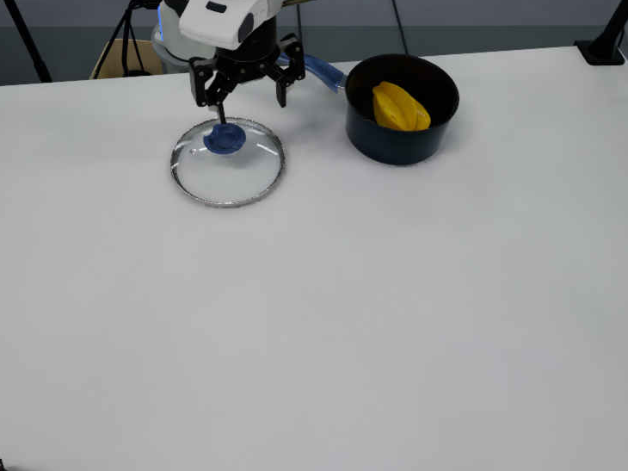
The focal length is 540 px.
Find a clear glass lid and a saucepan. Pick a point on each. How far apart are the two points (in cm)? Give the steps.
Clear glass lid: pixel (255, 159), depth ~ 80.6 cm
Saucepan: pixel (399, 72), depth ~ 89.8 cm
Difference in the image plane ~ 27.0 cm
Depth difference = 89.8 - 80.6 = 9.2 cm
Total distance = sqrt(difference in the image plane**2 + depth difference**2) = sqrt(27.0**2 + 9.2**2) = 28.5 cm
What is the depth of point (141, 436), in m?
0.59
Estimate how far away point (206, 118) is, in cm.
88.4
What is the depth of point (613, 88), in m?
0.98
